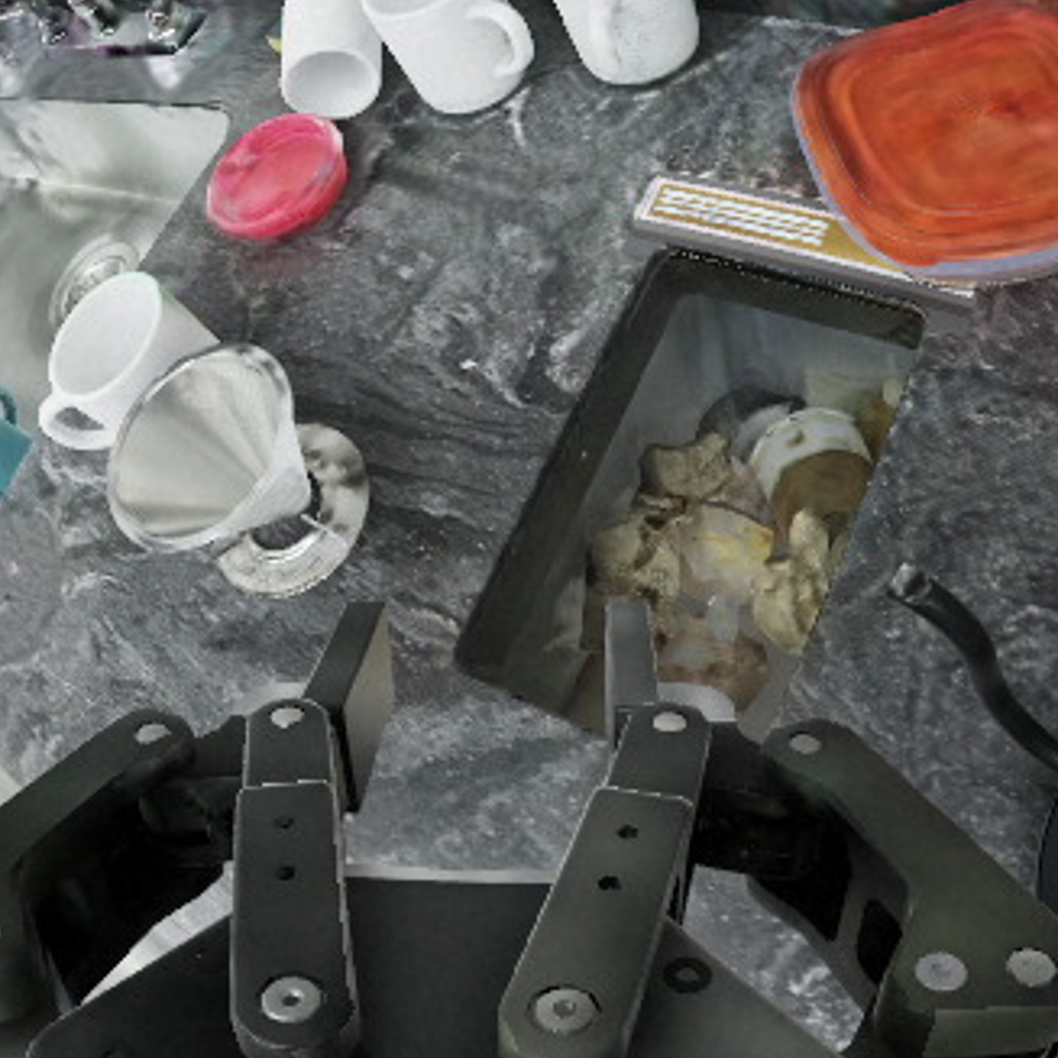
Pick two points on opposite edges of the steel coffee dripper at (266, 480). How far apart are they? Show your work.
Actual size ≈ 13.2 cm
Edge pixels: (128, 411), (362, 528)
Apparent size = √((362 − 128)² + (528 − 411)²) = 262 px
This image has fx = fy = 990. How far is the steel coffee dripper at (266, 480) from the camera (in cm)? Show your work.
Depth = focal length × actual size ÷ apparent size = 990 × 13.2 ÷ 262 = 49.9 cm
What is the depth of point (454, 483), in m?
0.480
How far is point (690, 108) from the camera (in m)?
0.536
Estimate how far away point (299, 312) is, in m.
0.564
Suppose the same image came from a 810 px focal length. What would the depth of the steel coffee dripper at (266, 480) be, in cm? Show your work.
Depth = focal length × actual size ÷ apparent size = 810 × 13.2 ÷ 262 = 40.8 cm
